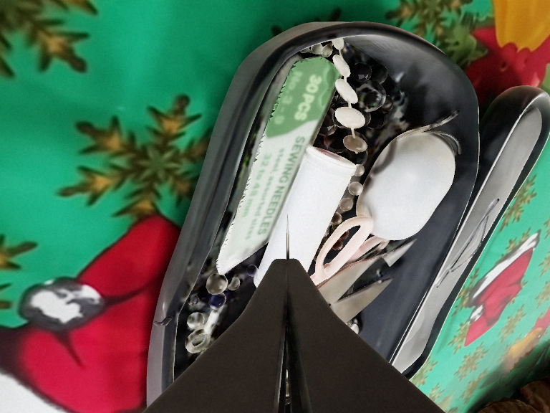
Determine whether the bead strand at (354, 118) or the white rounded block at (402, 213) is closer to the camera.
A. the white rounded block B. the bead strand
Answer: B
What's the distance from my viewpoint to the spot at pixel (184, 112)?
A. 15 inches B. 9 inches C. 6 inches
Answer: C
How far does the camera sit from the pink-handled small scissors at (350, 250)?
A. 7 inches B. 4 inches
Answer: A
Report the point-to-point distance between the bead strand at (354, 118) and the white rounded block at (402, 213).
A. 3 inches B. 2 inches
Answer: B
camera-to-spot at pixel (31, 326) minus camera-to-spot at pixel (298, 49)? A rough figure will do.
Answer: 1 inch
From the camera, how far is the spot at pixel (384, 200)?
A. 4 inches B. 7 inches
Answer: B
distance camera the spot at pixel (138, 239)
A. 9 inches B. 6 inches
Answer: B
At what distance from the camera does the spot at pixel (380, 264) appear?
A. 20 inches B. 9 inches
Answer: B
